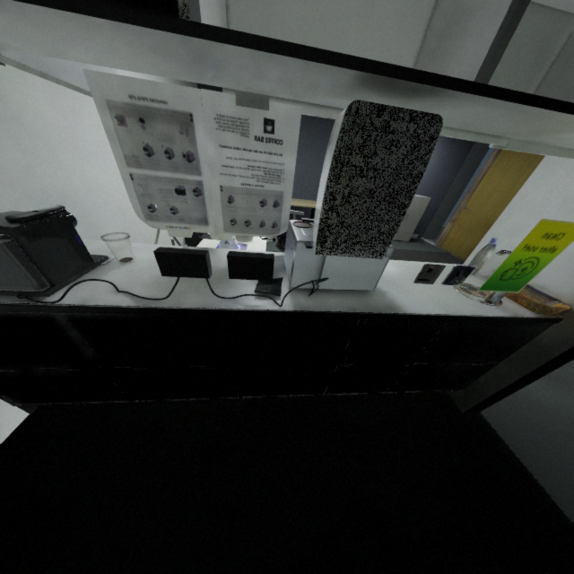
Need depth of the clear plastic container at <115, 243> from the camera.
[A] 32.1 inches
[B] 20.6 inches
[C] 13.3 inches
A

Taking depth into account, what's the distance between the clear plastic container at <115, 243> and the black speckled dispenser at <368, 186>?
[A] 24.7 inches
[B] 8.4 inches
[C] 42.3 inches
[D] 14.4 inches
C

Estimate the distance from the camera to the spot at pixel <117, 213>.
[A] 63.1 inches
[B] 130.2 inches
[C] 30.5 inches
A

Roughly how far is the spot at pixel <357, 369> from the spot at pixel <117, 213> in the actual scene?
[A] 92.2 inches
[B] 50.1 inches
A

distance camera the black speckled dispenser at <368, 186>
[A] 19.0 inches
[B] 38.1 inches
A

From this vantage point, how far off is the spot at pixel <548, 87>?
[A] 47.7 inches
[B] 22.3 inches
B

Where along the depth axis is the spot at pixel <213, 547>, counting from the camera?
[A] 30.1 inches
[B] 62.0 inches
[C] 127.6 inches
A

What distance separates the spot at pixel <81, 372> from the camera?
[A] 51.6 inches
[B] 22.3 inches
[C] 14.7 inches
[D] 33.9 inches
D

